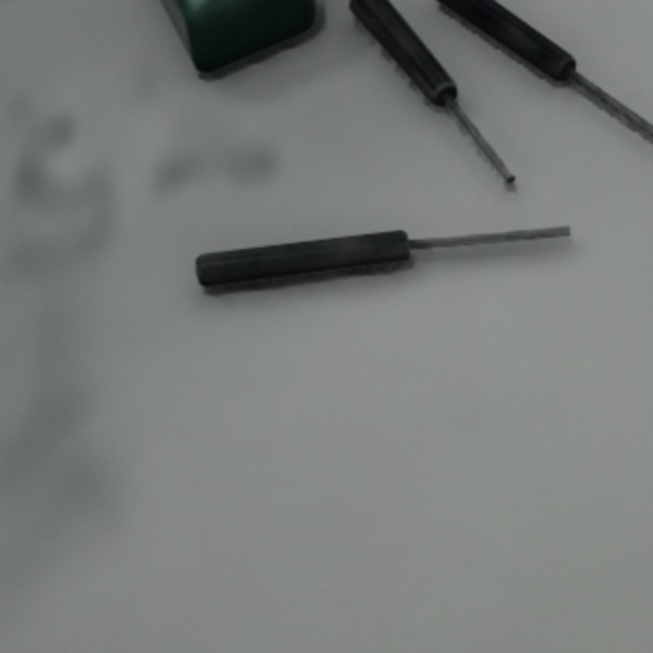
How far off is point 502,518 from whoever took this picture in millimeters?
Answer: Measured from the camera, point 502,518 is 457 mm away.
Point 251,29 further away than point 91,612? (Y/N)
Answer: Y
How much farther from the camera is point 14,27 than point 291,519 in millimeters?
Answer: From the camera, point 14,27 is more distant than point 291,519 by 106 mm.
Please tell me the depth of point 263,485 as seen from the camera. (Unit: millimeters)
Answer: In this image, the depth of point 263,485 is roughly 465 mm.
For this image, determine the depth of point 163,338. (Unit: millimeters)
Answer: By my estimate, point 163,338 is 494 mm from the camera.
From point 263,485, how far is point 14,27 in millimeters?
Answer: The actual distance between point 263,485 and point 14,27 is close to 157 mm.
